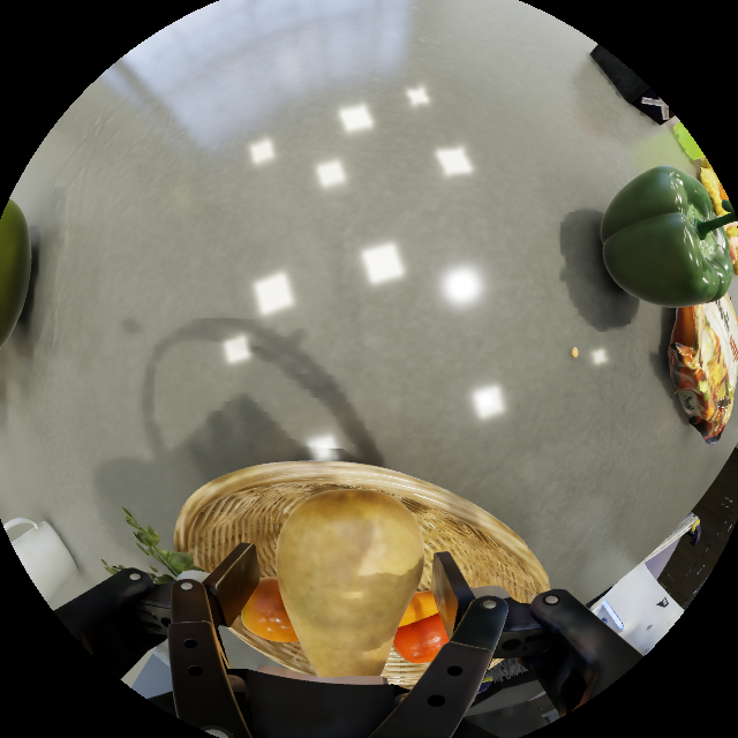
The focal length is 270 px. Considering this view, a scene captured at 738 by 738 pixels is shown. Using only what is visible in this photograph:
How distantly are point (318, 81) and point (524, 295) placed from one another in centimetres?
19.8

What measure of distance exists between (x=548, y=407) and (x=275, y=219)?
0.183m

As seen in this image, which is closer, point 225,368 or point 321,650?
point 321,650

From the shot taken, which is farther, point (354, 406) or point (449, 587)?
point (354, 406)

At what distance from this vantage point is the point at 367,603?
6.9cm

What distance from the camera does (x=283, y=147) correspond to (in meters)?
0.118

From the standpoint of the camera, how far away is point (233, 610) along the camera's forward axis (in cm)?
6.3

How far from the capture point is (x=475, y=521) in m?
0.078

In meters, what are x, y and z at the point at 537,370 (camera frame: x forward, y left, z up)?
(0.132, -0.093, -0.001)

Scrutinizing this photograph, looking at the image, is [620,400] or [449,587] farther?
[620,400]

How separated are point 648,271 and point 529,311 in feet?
0.247

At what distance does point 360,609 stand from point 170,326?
0.543 ft

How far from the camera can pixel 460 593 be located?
6.3 centimetres

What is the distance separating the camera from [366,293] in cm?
12.8

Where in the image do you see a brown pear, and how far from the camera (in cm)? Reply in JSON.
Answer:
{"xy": [344, 534], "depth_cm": 8.3}

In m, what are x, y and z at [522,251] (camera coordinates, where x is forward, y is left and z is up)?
(0.125, -0.085, 0.065)

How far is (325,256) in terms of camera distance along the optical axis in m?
0.126

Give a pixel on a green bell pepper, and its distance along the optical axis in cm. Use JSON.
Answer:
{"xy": [655, 248], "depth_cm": 7.0}

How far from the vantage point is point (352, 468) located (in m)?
0.078
